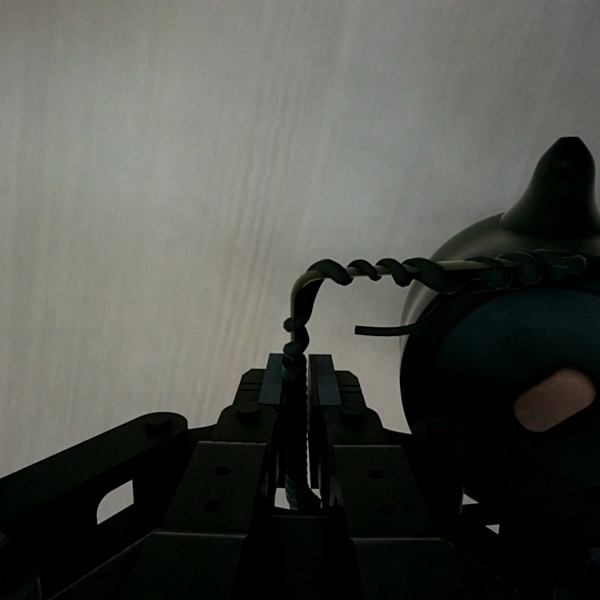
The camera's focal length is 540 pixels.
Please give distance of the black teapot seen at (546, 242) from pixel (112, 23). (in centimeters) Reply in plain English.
Close to 24.7 cm.
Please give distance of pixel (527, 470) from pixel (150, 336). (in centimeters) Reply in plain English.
Close to 25.4 cm.
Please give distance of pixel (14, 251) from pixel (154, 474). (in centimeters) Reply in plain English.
Close to 28.2 cm.
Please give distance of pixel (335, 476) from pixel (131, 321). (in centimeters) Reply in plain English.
Close to 25.2 cm.
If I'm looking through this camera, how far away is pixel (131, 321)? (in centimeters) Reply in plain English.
I'd say 31.8 cm.
